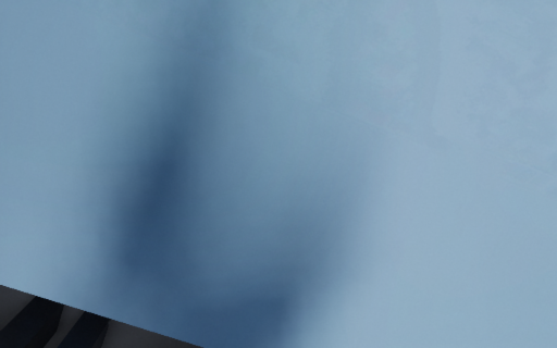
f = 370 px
camera-nearest of the point at (22, 336) and the point at (133, 332) ... The point at (22, 336)
depth to the point at (5, 308) ... 73.5cm
the point at (140, 338) distance from the point at (0, 335) ... 24.0cm
